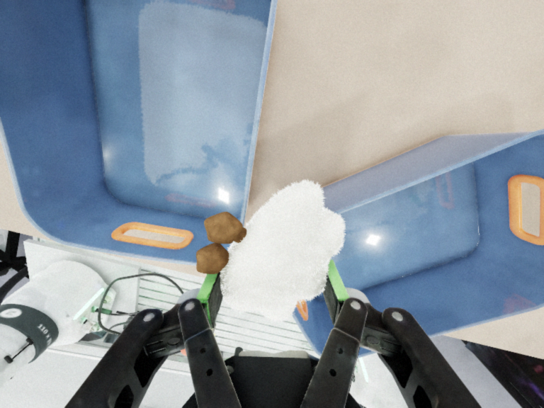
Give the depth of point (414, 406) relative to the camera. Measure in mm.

It's about 80 mm away.

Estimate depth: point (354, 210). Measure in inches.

It's about 10.4 in away.

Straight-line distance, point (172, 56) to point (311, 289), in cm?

I get 25.9 cm.

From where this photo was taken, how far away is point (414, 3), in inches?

Approximately 7.8 in.

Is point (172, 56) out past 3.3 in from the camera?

yes

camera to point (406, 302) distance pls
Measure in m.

Roughly 0.269 m from the viewpoint.

